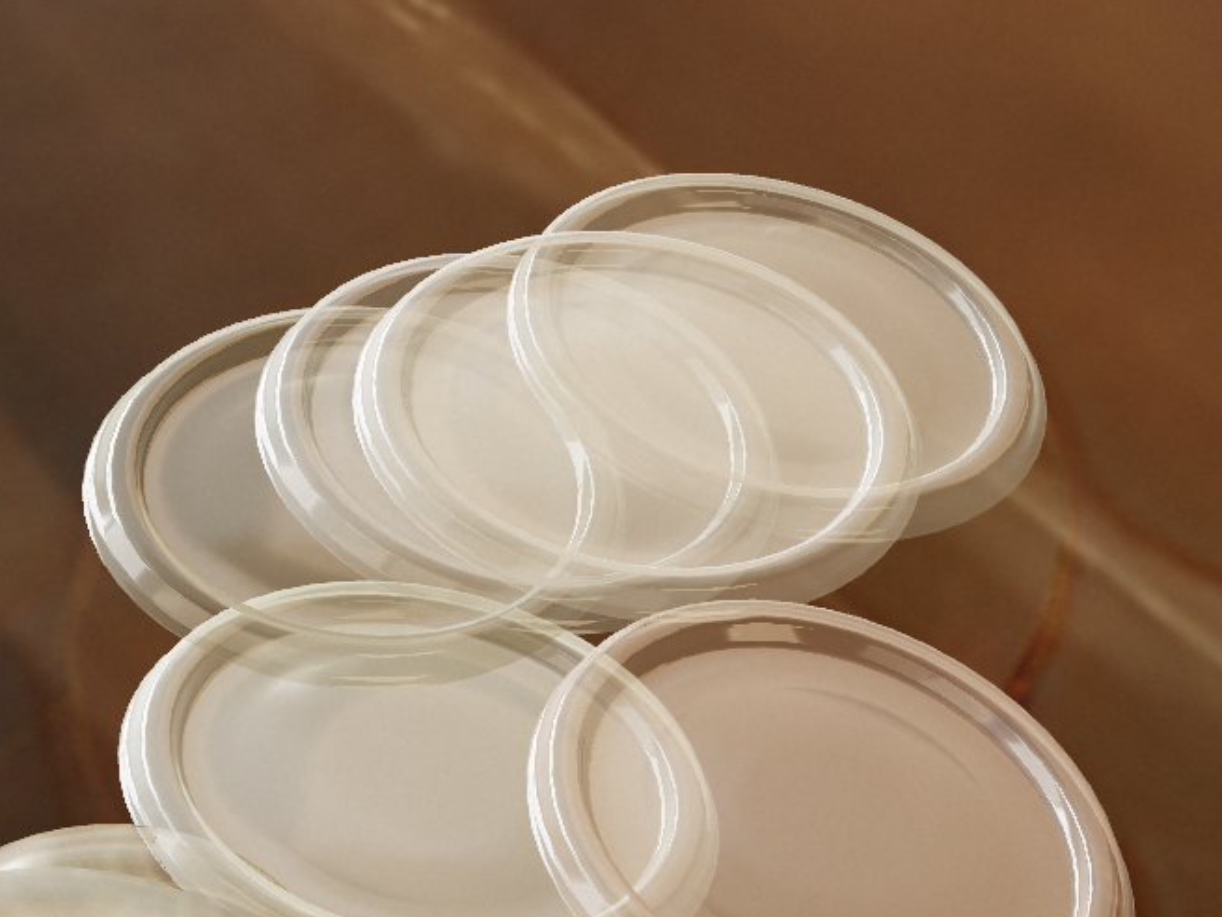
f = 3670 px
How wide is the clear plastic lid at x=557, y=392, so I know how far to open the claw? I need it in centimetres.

~7.1 cm

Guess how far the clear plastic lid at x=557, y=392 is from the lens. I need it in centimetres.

~45.6 cm

